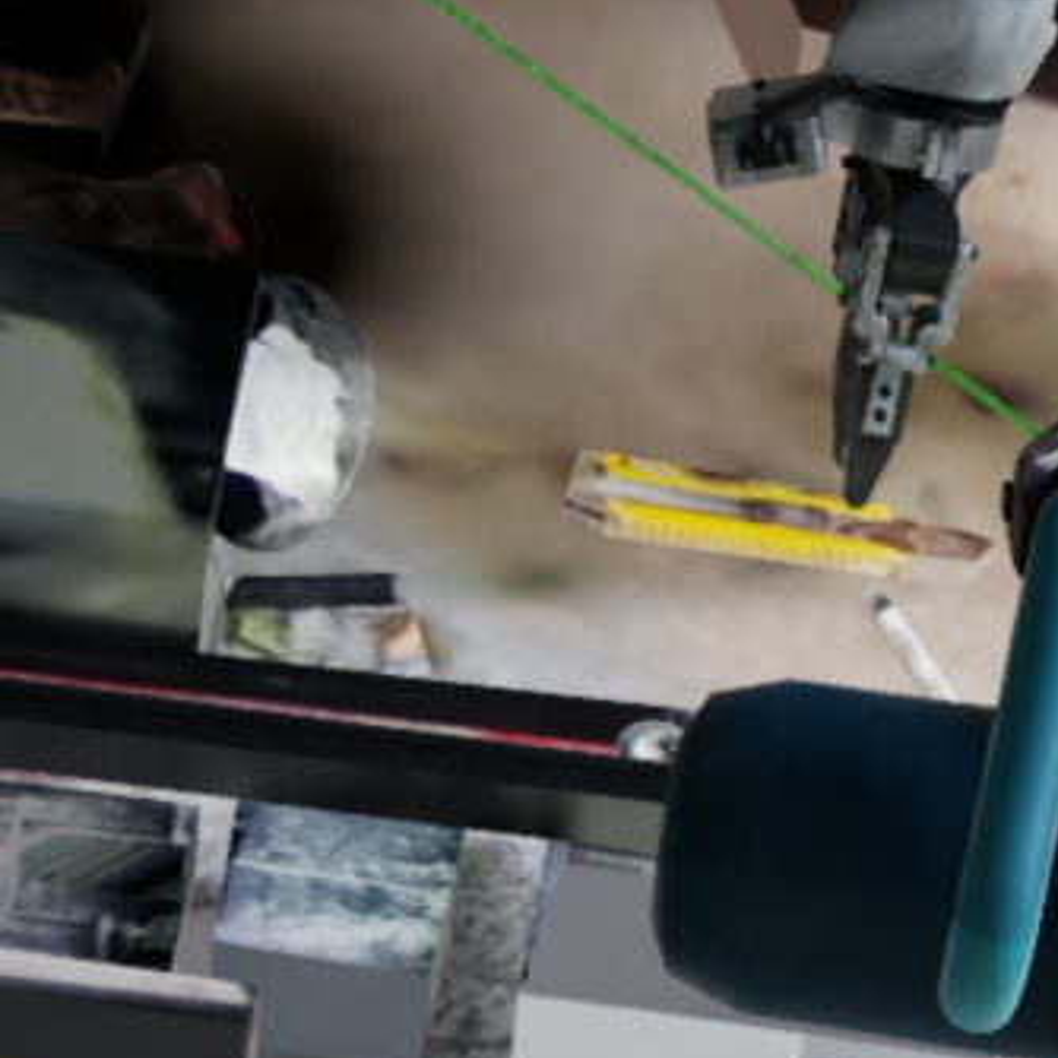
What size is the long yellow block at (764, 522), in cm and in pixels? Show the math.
Physical span ≈ 17.0 cm
Endpoints: (570, 486), (985, 564)
Span in pixels = √((985 - 570)² + (564 - 486)²) = 422 px
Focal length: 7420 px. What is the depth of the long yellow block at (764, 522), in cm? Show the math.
Distance = focal length · physical span / span in pixels = 7420 · 17.0 / 422 = 298.9 cm
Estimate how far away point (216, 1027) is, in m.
2.667
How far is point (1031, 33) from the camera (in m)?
2.714
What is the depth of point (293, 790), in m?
2.710
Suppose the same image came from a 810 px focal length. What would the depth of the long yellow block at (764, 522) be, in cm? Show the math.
Distance = focal length · physical span / span in pixels = 810 · 17.0 / 422 = 32.6 cm
